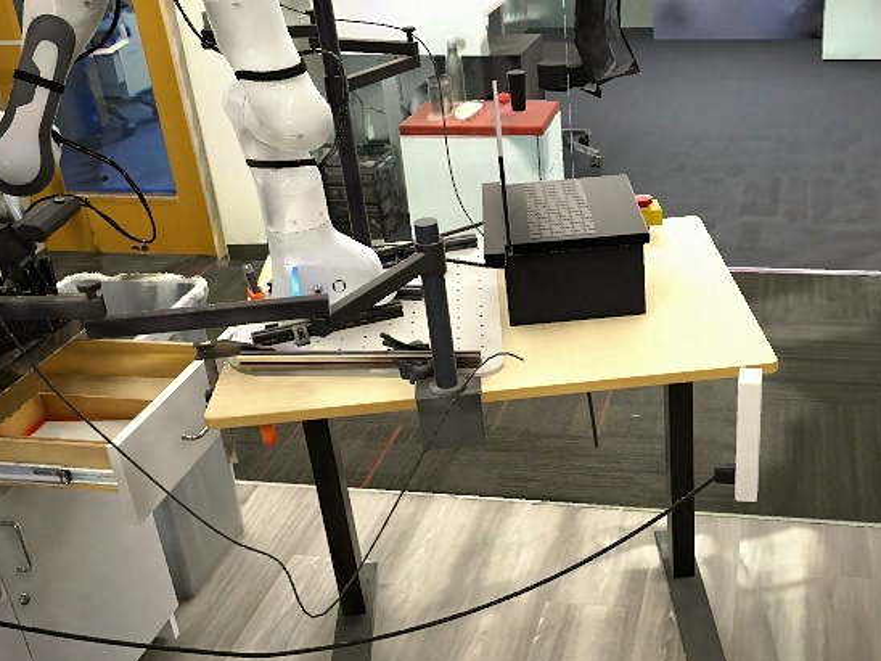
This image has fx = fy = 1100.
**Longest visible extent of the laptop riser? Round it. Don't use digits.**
twenty-four centimetres

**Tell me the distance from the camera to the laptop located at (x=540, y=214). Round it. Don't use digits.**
one hundred ninety-five centimetres

